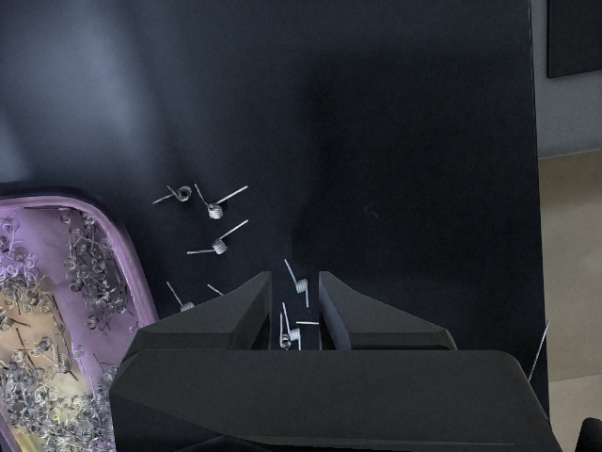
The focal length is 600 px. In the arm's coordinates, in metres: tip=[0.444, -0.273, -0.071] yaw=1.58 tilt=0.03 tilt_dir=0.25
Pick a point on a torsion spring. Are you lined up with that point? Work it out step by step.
Torsion spring: pixel (213, 210)
Going straight down, the gripper lands at: (295, 259)
Offset right in the picture ≈ -0.026 m
Offset up in the picture ≈ 0.021 m
Picture right, in the arm's axes = (cos(yaw), sin(yaw)) = (cos(1.58), sin(1.58)) = (-0.009, 1.000)
Picture up, in the arm's axes = (-sin(yaw), cos(yaw)) = (-1.000, -0.009)
Move = offset right × picture right + offset up × picture up = -0.026 × (-0.009, 1.000) + 0.021 × (-1.000, -0.009) = (-0.021, -0.026) m
Goal = tip + move = (0.444, -0.273) + (-0.021, -0.026) = (0.423, -0.299) m
Length of the move = √((-0.021)² + (-0.026)²) = 0.033 m
Lined up (within 0.02 m)? 0.033 ≥ 0.02, so no
